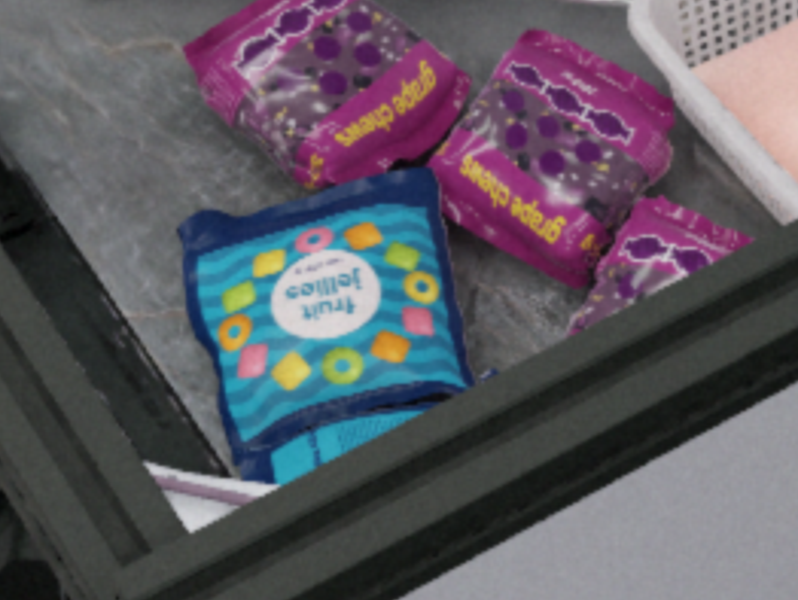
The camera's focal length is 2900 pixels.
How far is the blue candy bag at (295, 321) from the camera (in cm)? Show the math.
True size ≈ 17.5 cm
Opposite edges: (198, 342), (456, 289)
Size in the image = √((456 - 198)² + (342 - 289)²) = 263 px
Depth = focal length × true size / size in the image = 2900 × 17.5 / 263 = 193.0 cm
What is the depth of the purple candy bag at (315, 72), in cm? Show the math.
True size ≈ 16.8 cm
Opposite edges: (241, 9), (416, 158)
Size in the image = √((416 - 241)² + (158 - 9)²) = 230 px
Depth = focal length × true size / size in the image = 2900 × 16.8 / 230 = 211.8 cm
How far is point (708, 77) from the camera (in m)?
2.024
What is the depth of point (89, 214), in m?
2.008
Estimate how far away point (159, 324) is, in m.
1.958
